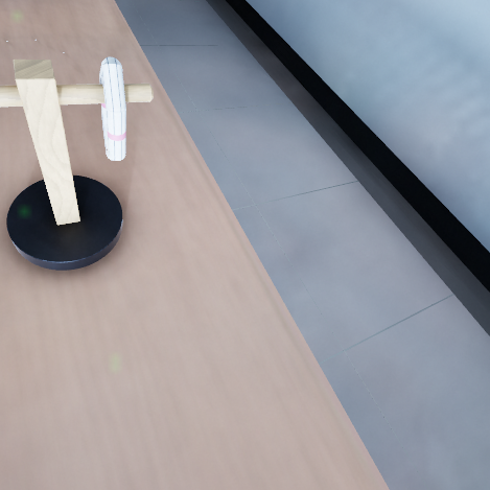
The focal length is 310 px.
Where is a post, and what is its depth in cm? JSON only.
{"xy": [87, 222], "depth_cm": 17.4}
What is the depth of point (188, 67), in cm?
173.6
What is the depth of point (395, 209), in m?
1.42
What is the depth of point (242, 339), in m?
0.17
